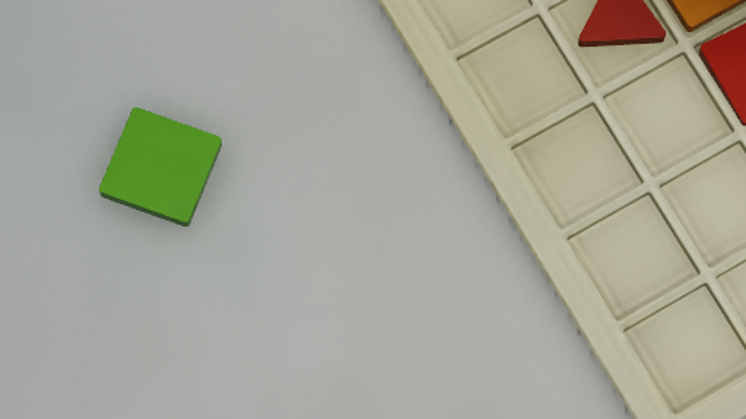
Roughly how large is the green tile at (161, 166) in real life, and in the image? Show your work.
Physical size ≈ 2.6 cm
Opposite edges: (115, 148), (205, 184)
Size in pixels = sqrt((205 - 115)^2 + (184 - 148)^2) = 97 px
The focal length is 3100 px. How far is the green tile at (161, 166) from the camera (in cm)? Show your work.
Depth = focal length * physical size / size in pixels = 3100 * 2.6 / 97 = 83.1 cm
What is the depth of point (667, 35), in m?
0.86
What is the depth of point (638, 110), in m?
0.85
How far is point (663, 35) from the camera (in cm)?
85.2
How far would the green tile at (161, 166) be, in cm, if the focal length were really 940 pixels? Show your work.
Depth = focal length * physical size / size in pixels = 940 * 2.6 / 97 = 25.2 cm
